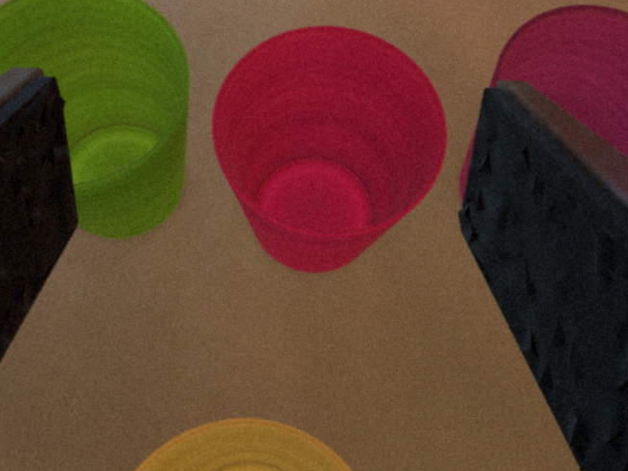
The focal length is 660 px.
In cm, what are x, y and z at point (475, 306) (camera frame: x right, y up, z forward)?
(6.9, -3.0, 28.0)

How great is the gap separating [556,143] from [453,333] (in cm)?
21.4

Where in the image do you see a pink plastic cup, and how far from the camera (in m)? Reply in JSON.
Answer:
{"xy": [333, 161], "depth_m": 0.293}

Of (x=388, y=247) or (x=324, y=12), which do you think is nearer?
(x=388, y=247)

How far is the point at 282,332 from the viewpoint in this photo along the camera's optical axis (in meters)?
0.271

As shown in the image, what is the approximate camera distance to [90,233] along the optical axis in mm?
279

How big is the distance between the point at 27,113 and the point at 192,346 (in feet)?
0.659

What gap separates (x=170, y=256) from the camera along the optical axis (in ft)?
0.912

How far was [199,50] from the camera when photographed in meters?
0.312

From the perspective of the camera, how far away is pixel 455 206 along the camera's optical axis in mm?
295

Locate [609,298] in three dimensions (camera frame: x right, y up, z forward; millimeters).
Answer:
(25, -5, 55)

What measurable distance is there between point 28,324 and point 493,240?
23.1 centimetres

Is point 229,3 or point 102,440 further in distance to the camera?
point 229,3

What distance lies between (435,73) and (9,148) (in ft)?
0.892

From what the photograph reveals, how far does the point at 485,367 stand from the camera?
0.893ft

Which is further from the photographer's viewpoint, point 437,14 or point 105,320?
point 437,14

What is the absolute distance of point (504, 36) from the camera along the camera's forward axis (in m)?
0.326

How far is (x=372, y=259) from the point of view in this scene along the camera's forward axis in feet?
0.932
